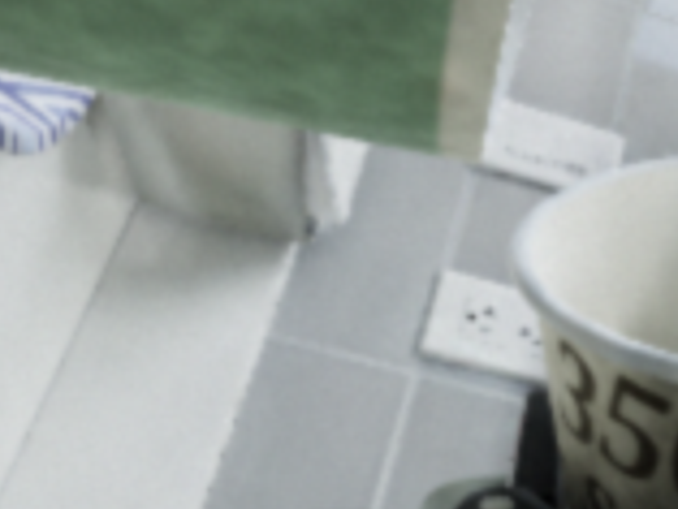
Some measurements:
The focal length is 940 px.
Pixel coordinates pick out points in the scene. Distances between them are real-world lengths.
Query: Pixel column 321, row 45 is how far from pixel column 649, row 446? Tell me briefly.
Result: It comes to 6.8 cm.
Query: How far would I have to move to get from pixel column 313, row 377 to pixel column 382, row 476 in a straight line? Tell me briefly.
Result: About 8.3 cm apart.
Query: What is the depth value of pixel column 313, row 377? Tell me briefly.
Result: 65.8 cm.
Query: From where the camera sits, does pixel column 649, row 446 lie nearer than pixel column 615, row 105?
Result: yes
Query: distance camera pixel column 658, row 338
Tell me briefly.
Result: Looks like 16.9 cm.
